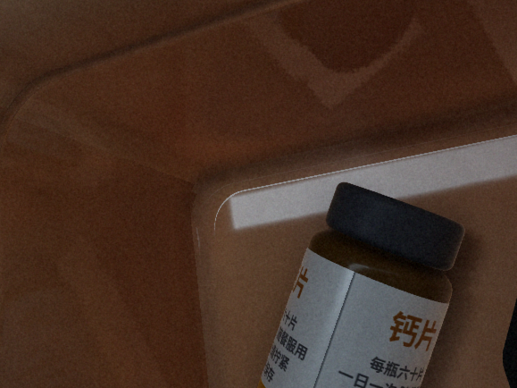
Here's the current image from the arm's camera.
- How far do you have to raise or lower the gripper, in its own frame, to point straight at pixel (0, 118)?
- The up/down offset of pixel (0, 118) from the tool axis, in the tool frame, is 4.1 cm down.
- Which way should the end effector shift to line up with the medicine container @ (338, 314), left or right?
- That's right.
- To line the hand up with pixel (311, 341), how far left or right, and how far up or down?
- The move is 4.1 cm to the right and 11.1 cm down.
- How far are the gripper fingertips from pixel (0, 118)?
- 16.6 cm in a straight line.
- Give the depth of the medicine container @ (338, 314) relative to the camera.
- It's roughly 23.5 cm from the lens.
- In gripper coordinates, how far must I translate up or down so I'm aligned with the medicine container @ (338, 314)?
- The up/down move of the end effector in its own frame that lines it up with the medicine container @ (338, 314) is 10.0 cm down.
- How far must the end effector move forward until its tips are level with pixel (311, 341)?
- Roughly 11.5 cm ahead of the tips.
